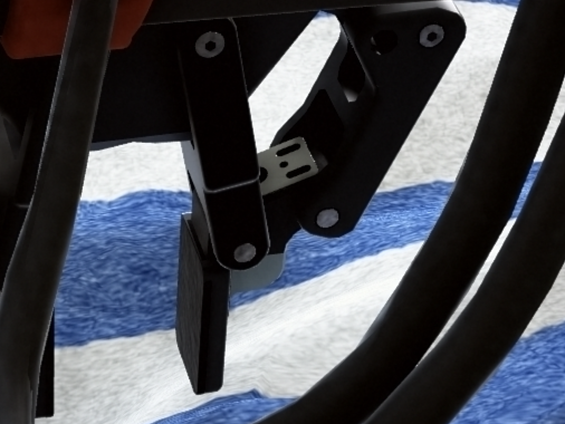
If you measured straight from the spot at (83, 369) to the spot at (15, 188) with a ruler, what would you get?
1. 2.4 inches 2. 3.9 inches
Answer:
2.
Where along the depth axis is the spot at (83, 369), counting from the camera?
1. 19.9 inches 2. 36.6 inches
Answer:
1.
How far from the camera would you say the spot at (459, 325) is?
1. 58.1 inches 2. 6.9 inches 3. 14.0 inches 4. 28.6 inches
Answer:
2.
Which is closer: the spot at (15, 188), the spot at (533, 326)?
1. the spot at (533, 326) 2. the spot at (15, 188)
Answer:
2.
Can you tell how far the spot at (276, 422) is from the camera?
1. 15.0 inches 2. 7.6 inches
Answer:
2.
how far the spot at (459, 325) from the spot at (326, 327)
1. 2.7 inches 2. 12.7 inches 3. 5.9 inches
Answer:
2.
What distance separates the spot at (80, 301) from the camera?
1. 5.8 inches 2. 10.9 inches 3. 20.5 inches
Answer:
3.
distance camera the spot at (326, 327)
1. 36.7 inches 2. 19.5 inches
Answer:
2.
